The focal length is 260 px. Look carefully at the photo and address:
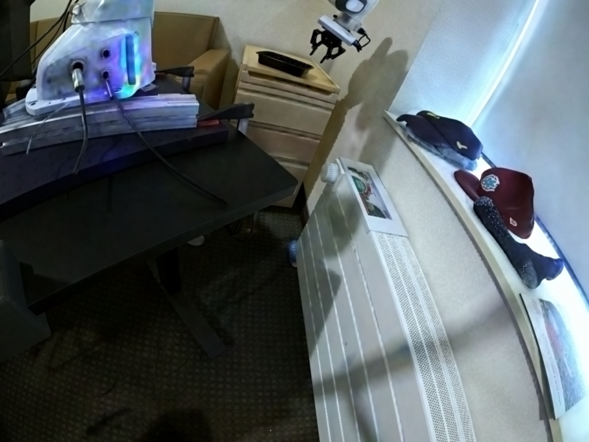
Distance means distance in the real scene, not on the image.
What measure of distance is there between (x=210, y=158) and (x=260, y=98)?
0.668m

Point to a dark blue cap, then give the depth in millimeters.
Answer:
(434,133), 582 millimeters

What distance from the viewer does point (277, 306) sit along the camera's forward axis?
102.7cm

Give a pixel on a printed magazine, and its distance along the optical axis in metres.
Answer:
(539, 311), 0.284 metres

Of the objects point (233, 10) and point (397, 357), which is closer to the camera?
point (397, 357)

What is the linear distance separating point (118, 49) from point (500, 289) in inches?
26.84

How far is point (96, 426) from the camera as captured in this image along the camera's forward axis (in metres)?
0.469

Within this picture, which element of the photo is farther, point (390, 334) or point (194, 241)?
point (194, 241)

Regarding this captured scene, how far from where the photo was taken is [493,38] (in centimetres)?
53.2

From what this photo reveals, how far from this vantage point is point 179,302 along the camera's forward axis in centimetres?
82.3

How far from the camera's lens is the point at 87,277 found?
177 mm

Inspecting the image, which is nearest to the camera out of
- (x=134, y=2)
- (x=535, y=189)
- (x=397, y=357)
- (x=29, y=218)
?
(x=29, y=218)

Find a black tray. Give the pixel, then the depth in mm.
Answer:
(268,61), 852 mm

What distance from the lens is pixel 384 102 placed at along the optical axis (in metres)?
0.776

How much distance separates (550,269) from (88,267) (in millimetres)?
717

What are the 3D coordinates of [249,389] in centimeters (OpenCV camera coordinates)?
(-15.6, 58.4, 76.2)

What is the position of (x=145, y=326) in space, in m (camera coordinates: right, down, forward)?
(-0.544, 0.383, 0.784)

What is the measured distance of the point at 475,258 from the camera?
0.404 meters

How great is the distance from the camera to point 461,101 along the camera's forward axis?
28.44 inches

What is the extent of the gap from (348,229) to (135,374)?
2.747 feet

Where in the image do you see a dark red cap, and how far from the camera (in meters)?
(510,201), 0.491 meters
